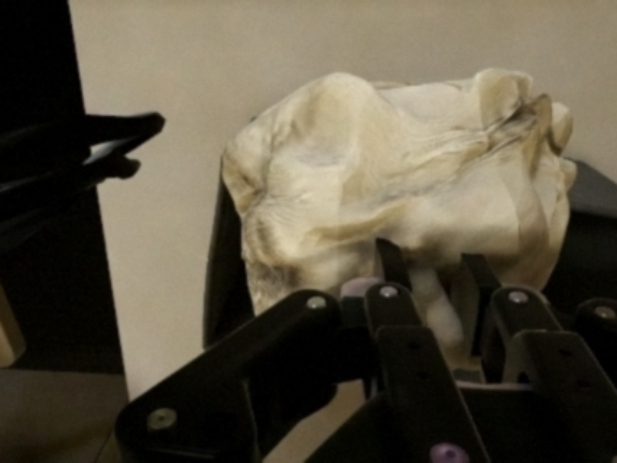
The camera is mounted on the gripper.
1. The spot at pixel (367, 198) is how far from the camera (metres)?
0.169 m.
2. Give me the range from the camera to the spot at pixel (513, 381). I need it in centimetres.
10.5 cm.
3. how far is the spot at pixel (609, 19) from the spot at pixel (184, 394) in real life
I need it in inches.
16.6 in.
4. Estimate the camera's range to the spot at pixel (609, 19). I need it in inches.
14.8 in.
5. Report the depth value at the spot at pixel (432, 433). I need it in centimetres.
7.6 cm.
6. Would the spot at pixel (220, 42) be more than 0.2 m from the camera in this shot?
Yes.
